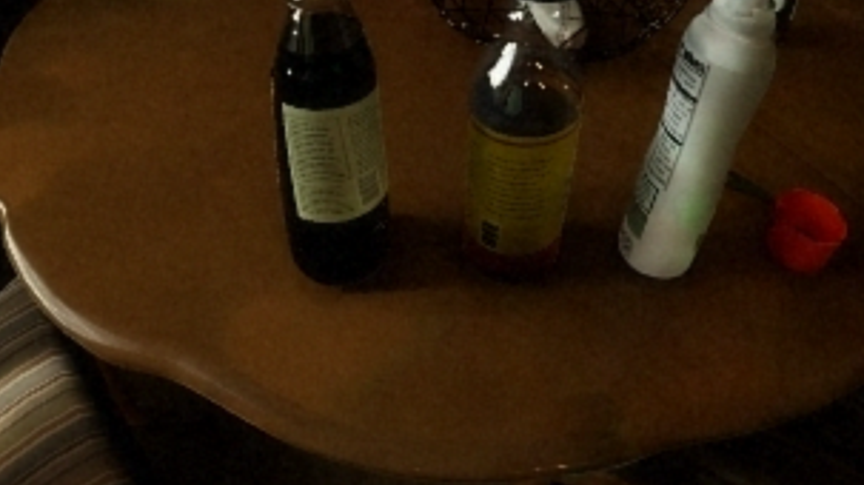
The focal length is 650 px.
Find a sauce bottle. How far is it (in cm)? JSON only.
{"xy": [528, 138], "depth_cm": 31.2}
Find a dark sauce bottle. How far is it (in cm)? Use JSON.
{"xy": [352, 144], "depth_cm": 31.6}
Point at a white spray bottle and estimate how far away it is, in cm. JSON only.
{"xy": [731, 58], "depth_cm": 28.5}
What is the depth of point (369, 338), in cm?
37.5
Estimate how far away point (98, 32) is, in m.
0.594
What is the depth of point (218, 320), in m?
0.376
